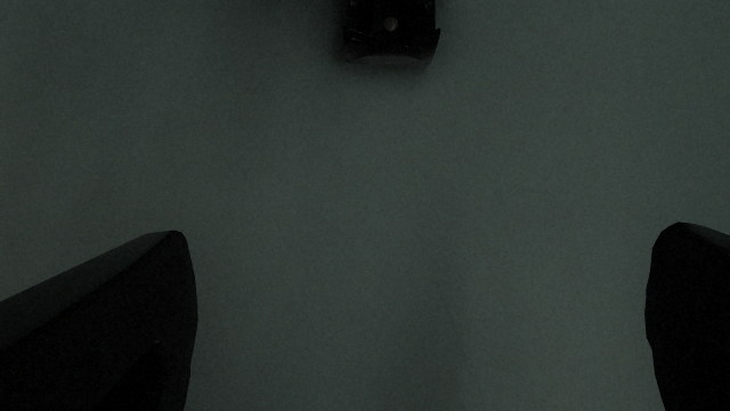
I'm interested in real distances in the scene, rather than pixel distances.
| straight-line distance the point at (x=517, y=66) to the point at (x=192, y=54) | 0.086 metres |
| the point at (x=321, y=193) range from camera | 0.156 metres |
| 3D distance between the point at (x=81, y=93) and the point at (x=321, y=193) | 0.069 metres |
| dist the point at (x=680, y=18) to the point at (x=444, y=46) | 0.063 metres |
| depth of the point at (x=517, y=66) | 0.162 metres |
| the point at (x=192, y=54) camera depth | 0.164 metres |
